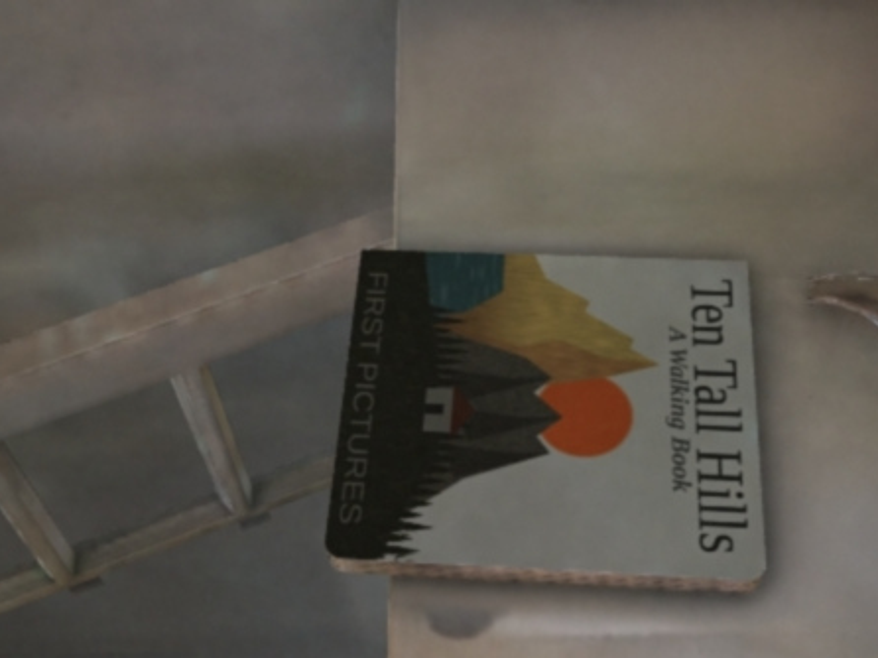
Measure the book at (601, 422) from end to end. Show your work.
Actual size: about 18.0 cm
Opposite edges: (340, 415), (757, 427)
Apparent size = sqrt((757 - 340)^2 + (427 - 415)^2) = 417 px
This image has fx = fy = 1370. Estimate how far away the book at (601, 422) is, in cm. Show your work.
Distance from the camera = focal length * actual size / apparent size = 1370 * 18.0 / 417 = 59.1 cm
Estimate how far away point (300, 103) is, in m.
0.854
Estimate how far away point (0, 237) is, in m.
0.971
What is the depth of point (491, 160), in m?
0.699
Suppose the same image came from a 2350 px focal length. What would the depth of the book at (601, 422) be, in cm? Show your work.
Distance from the camera = focal length * actual size / apparent size = 2350 * 18.0 / 417 = 101.4 cm
